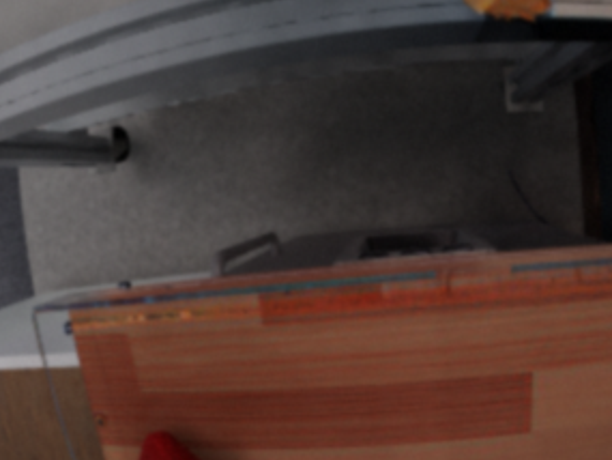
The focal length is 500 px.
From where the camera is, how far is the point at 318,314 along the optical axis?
21.1 centimetres

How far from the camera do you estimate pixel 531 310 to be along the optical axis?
7.63 inches

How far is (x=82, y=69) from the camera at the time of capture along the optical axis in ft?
0.770

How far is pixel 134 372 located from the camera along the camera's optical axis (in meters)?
0.230

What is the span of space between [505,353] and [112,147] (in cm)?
68.0

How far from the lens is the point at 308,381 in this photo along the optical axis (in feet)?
0.703

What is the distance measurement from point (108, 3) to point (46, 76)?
66mm

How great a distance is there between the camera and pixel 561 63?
0.403 m

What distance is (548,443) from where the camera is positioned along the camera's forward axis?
0.196 m

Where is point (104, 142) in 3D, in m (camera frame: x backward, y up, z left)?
(-0.718, 0.135, 0.305)

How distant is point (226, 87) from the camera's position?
1.916 ft

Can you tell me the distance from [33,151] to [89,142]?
0.420 feet

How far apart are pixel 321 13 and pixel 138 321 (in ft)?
0.529

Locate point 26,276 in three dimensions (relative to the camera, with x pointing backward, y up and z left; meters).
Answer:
(-0.879, -0.072, 0.544)

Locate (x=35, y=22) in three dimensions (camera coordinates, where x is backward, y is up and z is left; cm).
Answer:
(-28.3, 13.8, 18.0)

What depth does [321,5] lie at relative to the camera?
0.211 meters
